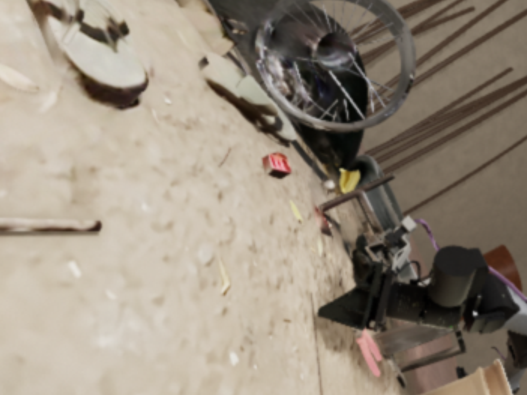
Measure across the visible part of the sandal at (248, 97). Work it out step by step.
Real size ≈ 6.4 cm
Edges: (238, 110), (259, 85)
Apparent size = √((259 - 238)² + (110 - 85)²) = 33 px
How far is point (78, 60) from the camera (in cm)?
21.8
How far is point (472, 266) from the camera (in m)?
0.292
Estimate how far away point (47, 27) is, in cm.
19.6
